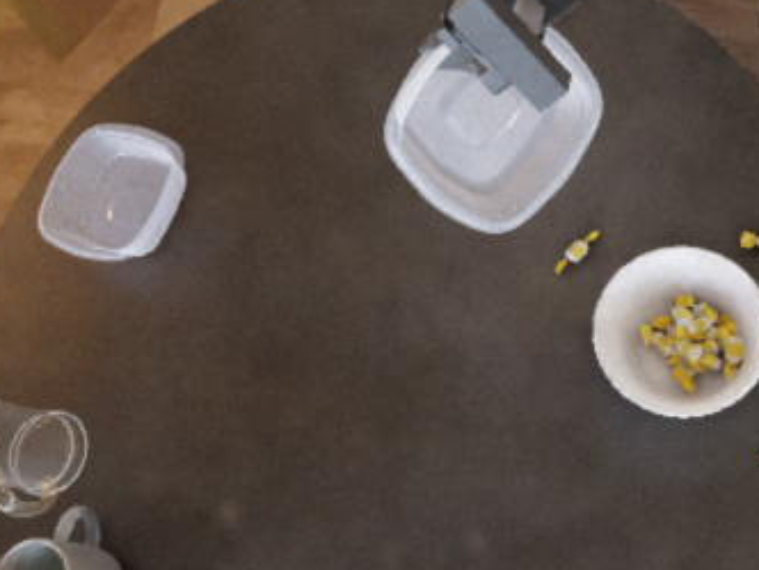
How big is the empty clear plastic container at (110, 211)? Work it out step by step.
Physical size ≈ 17.8 cm
Opposite edges: (82, 257), (146, 128)
Apparent size = √((146 - 82)² + (257 - 128)²) = 144 px
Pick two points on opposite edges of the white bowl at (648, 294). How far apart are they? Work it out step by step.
Physical size ≈ 16.0 cm
Opposite edges: (682, 247), (682, 416)
Apparent size = 416 - 247 = 169 px
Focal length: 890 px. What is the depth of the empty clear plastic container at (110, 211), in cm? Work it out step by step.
Distance from the camera = focal length · physical size / apparent size = 890 · 17.8 / 144 = 110.0 cm
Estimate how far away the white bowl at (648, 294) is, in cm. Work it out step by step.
Distance from the camera = focal length · physical size / apparent size = 890 · 16.0 / 169 = 84.3 cm
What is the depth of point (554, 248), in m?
0.97
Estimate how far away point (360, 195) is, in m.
1.05
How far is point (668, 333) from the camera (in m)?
0.88
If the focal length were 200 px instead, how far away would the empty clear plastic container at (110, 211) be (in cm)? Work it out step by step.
Distance from the camera = focal length · physical size / apparent size = 200 · 17.8 / 144 = 24.7 cm
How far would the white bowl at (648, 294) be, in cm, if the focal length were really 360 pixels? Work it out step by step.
Distance from the camera = focal length · physical size / apparent size = 360 · 16.0 / 169 = 34.1 cm
